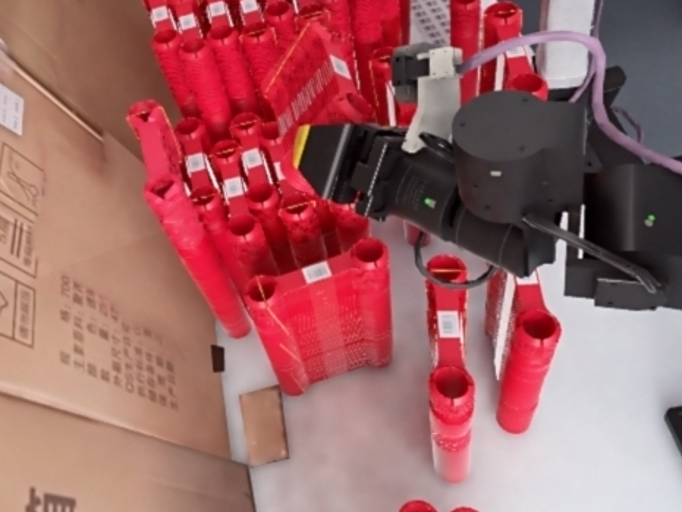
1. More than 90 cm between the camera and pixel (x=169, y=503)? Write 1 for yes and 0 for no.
0
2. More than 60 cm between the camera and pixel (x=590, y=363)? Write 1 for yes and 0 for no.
1
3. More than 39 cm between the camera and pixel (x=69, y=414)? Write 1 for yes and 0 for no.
1
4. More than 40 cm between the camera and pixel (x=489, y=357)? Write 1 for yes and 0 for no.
1
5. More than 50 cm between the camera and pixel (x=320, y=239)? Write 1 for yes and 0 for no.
1
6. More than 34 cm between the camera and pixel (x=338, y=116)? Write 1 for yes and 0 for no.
1
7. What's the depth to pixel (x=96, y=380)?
Roughly 66.2 cm.
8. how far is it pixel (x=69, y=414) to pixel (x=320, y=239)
~32.3 cm
